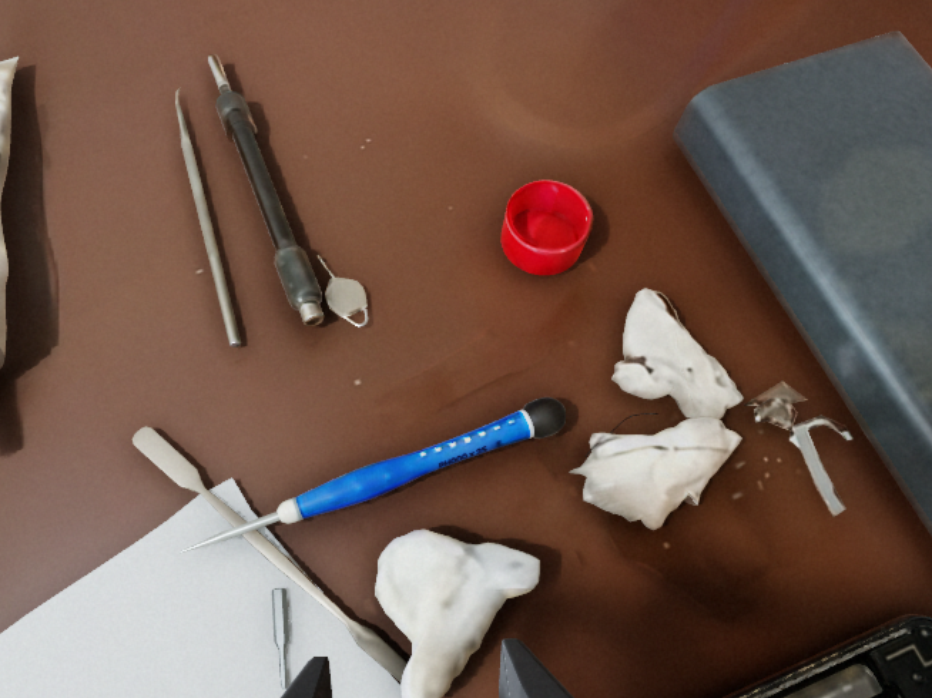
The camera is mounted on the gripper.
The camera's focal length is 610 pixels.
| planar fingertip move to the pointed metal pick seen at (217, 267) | Left: 7 cm and up: 5 cm. |
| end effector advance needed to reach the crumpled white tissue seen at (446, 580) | 6 cm. |
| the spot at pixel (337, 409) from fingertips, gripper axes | Left: 2 cm, up: 1 cm and forward: 11 cm. |
